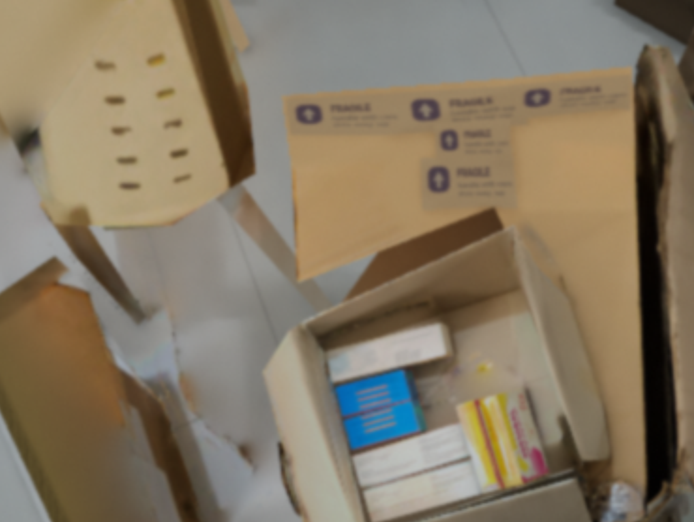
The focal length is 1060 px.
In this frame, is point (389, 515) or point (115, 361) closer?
point (389, 515)

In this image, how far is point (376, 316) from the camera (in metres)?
1.30

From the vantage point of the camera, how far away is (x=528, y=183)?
1.31 meters

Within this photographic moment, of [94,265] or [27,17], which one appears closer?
[27,17]

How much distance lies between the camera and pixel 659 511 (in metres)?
1.24

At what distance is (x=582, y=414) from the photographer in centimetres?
118.0

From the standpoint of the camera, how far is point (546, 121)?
1.31 m

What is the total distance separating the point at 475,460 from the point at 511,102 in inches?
17.36

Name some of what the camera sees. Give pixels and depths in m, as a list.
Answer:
- blue medicine box (362, 427): 1.258 m
- yellow medicine box (484, 451): 1.204 m
- beige chair (158, 124): 1.533 m

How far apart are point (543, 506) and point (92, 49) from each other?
93.8cm

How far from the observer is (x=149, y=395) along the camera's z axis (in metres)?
1.74

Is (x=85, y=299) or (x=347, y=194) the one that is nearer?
(x=347, y=194)

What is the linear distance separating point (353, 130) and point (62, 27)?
545 millimetres

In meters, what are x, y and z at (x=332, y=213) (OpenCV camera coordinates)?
(-0.018, -0.060, 1.341)

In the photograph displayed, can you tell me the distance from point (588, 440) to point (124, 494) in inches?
32.99

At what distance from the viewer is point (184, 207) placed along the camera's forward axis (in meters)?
1.48

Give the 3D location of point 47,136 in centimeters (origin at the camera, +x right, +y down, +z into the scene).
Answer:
(-43.6, -18.2, 155.6)

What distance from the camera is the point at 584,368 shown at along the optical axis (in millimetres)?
1220
